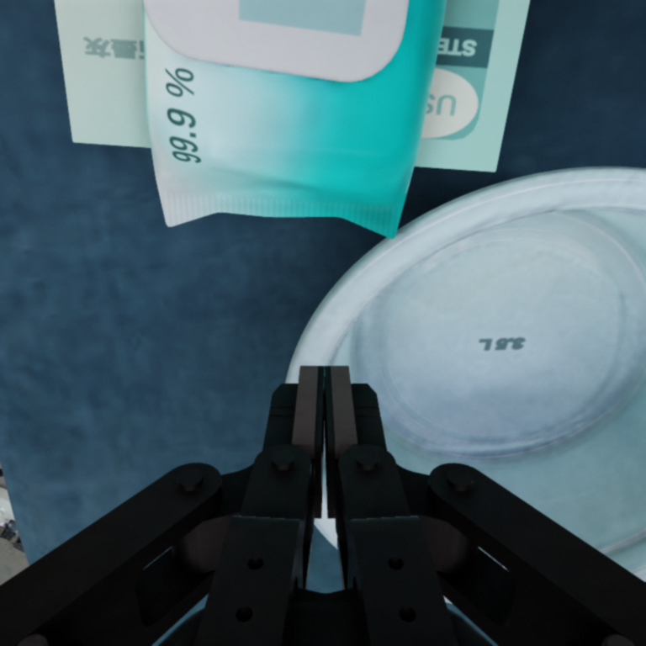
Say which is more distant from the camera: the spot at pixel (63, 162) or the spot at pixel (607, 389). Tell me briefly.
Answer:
I'd go with the spot at pixel (607, 389).
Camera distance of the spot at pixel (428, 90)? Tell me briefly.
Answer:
It's 18.8 centimeters away.
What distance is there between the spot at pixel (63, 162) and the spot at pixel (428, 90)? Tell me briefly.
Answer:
21.5 centimeters or so.
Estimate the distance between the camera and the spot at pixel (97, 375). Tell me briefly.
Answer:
Looks like 37.6 centimeters.
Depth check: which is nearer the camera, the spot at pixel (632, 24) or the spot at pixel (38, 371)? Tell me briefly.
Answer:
The spot at pixel (632, 24) is the nearer one.
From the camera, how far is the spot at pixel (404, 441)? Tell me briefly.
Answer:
Maybe 39.1 centimeters.
